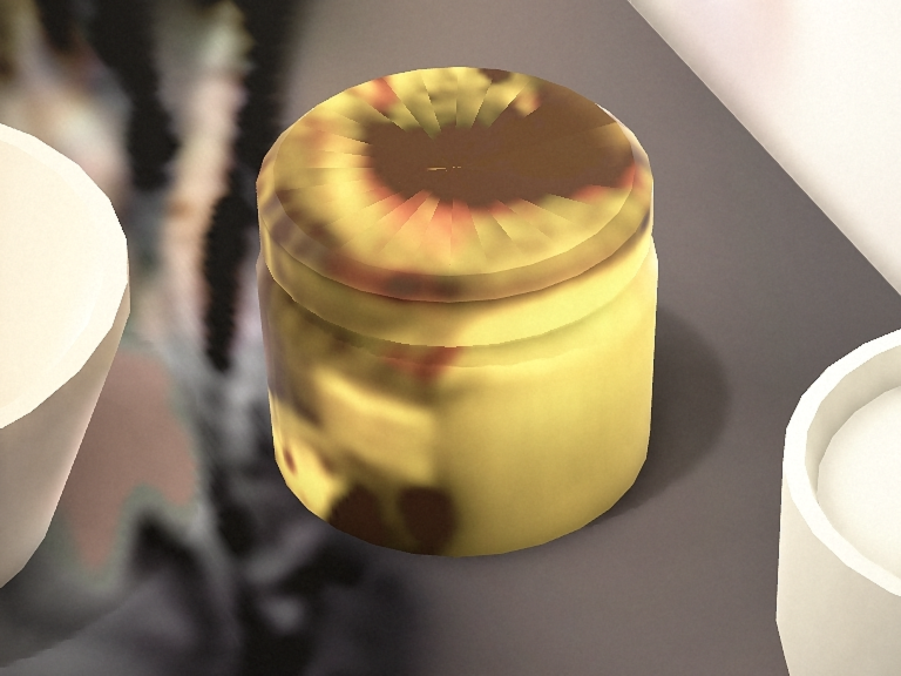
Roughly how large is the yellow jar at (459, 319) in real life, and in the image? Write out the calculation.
Actual size ≈ 8.4 cm
Edges: (445, 68), (473, 556)
Apparent size = √((473 − 445)² + (556 − 68)²) = 489 px
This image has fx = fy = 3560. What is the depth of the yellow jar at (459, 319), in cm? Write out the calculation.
Distance from the camera = focal length × actual size ÷ apparent size = 3560 × 8.4 ÷ 489 = 61.2 cm
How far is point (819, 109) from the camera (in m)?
0.686
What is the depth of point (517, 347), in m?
0.576
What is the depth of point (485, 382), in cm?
57.5
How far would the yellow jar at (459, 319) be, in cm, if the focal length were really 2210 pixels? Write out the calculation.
Distance from the camera = focal length × actual size ÷ apparent size = 2210 × 8.4 ÷ 489 = 38.0 cm
